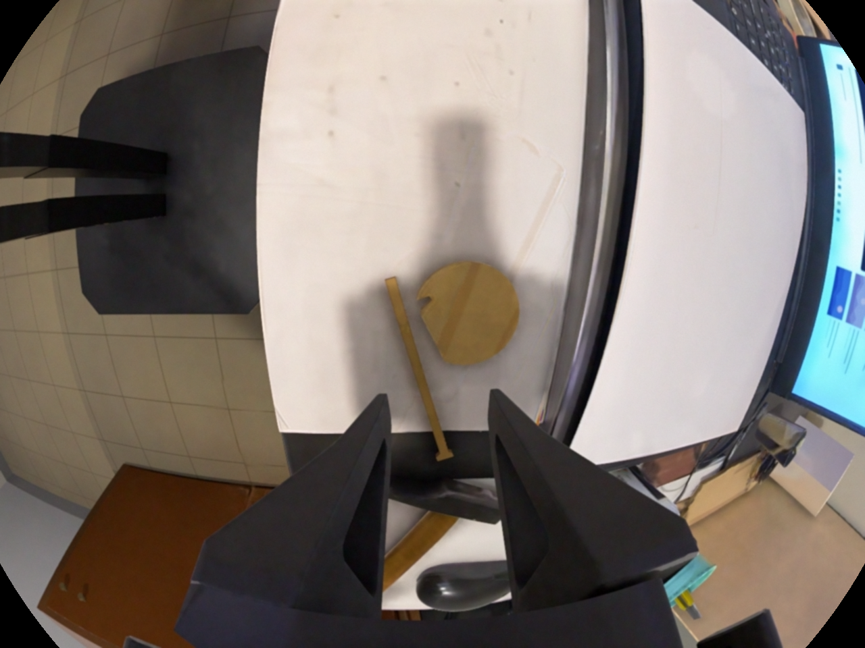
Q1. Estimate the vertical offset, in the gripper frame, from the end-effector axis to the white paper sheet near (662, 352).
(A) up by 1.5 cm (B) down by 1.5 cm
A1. B

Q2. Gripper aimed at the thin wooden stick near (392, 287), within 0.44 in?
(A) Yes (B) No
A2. B

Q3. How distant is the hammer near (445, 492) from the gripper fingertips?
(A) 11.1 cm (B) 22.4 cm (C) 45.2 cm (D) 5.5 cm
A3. A

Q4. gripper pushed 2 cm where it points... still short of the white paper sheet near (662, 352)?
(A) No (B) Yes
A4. B

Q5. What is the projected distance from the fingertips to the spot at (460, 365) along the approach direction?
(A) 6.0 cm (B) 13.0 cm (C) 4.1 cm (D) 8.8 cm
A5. A

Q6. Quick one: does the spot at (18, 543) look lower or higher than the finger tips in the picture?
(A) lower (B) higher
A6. A

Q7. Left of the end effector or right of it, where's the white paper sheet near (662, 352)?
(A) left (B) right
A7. B

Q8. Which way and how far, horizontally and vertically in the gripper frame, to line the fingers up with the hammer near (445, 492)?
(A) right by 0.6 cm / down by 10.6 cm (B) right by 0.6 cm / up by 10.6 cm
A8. A

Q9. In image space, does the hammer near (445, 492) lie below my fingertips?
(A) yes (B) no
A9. A

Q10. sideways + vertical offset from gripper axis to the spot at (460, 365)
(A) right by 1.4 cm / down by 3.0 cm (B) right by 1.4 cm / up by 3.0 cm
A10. A

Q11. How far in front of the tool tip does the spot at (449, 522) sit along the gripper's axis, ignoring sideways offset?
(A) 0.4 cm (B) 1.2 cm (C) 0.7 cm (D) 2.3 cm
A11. D

